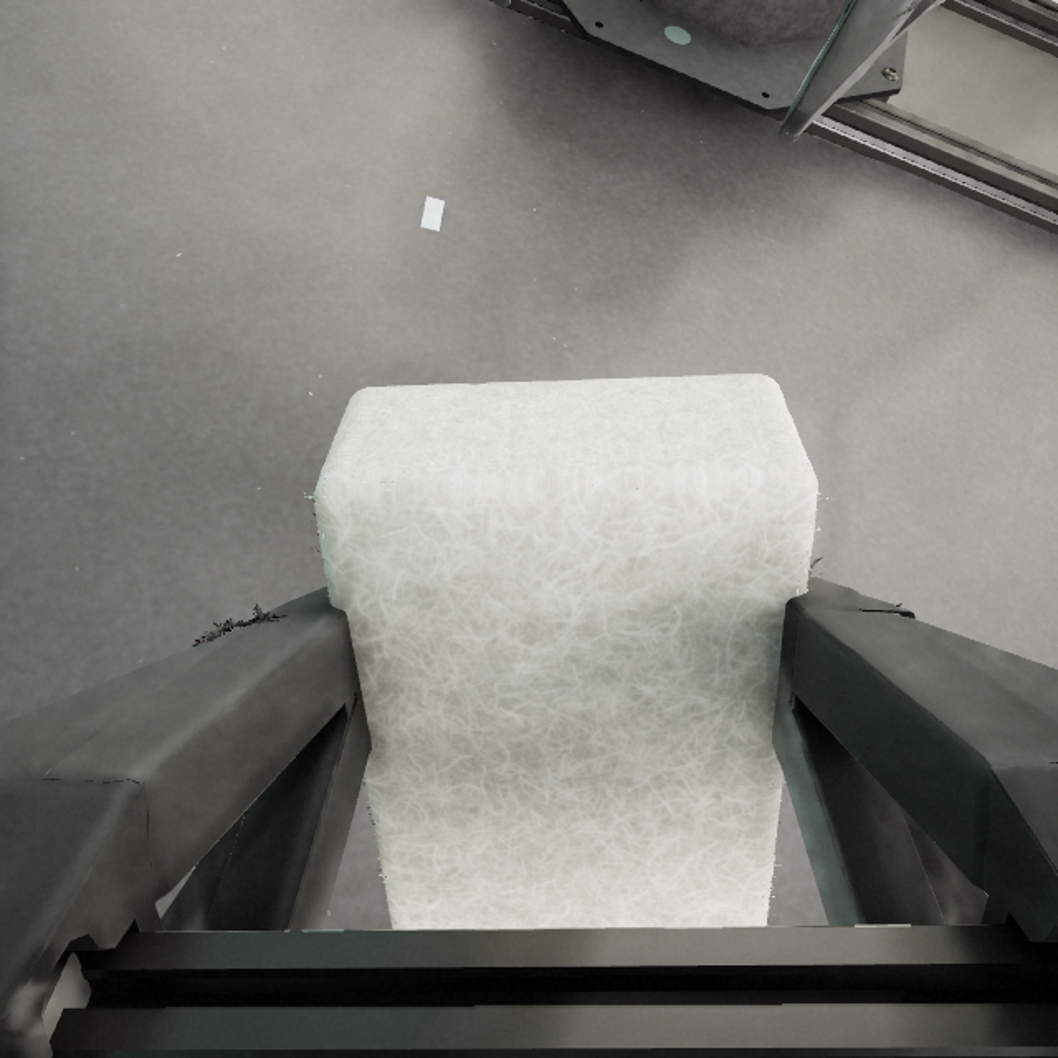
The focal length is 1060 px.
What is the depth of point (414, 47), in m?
0.48
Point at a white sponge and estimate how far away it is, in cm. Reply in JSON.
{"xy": [514, 731], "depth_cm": 13.9}
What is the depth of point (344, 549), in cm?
12.4
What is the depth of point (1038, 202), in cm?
54.1
